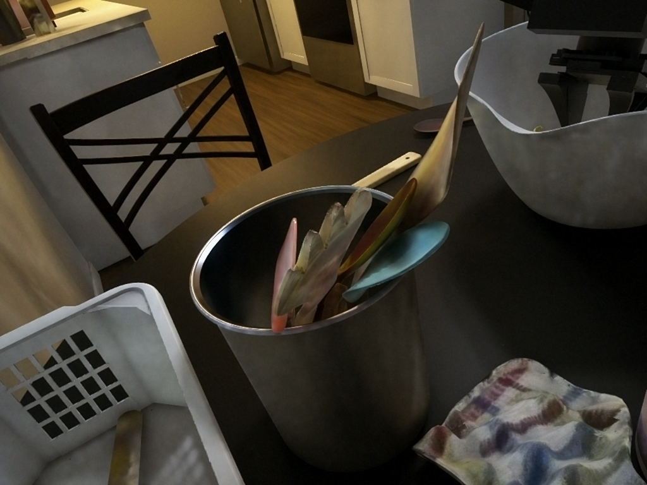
Q1. Looking at this photo, is the white plastic basket located at (126, 348) farther from the camera than the spot at (19, 99)? (Y/N)
A1. N

Q2. Of the spot at (130, 434) and the teal utensil located at (386, 259), which has the smaller depth?
A2. teal utensil located at (386, 259)

Q3. Depth estimate for the spot at (313, 197), please. Answer in mm. Leave out the unit.
A3. 353

Q4. Is it the case that the spot at (152, 430) lies farther from the camera than the spot at (82, 275)? (Y/N)
A4. N

Q5. distance from camera to the spot at (543, 14) in mm? Leave out the unit.
A5. 415

